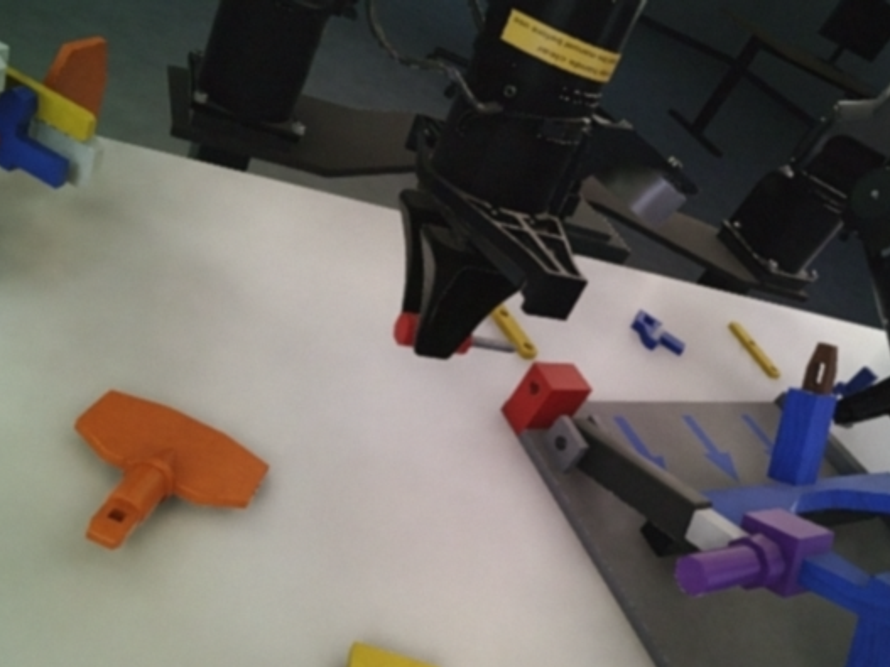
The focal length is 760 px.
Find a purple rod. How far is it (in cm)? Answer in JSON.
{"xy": [691, 568], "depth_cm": 31.6}
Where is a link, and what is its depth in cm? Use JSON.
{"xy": [757, 353], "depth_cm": 68.3}
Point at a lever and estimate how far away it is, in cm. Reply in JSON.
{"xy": [642, 321], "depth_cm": 61.9}
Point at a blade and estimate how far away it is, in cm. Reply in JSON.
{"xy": [215, 477], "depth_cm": 31.5}
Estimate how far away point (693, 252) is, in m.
0.803
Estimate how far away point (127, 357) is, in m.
0.358
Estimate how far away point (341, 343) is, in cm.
43.8
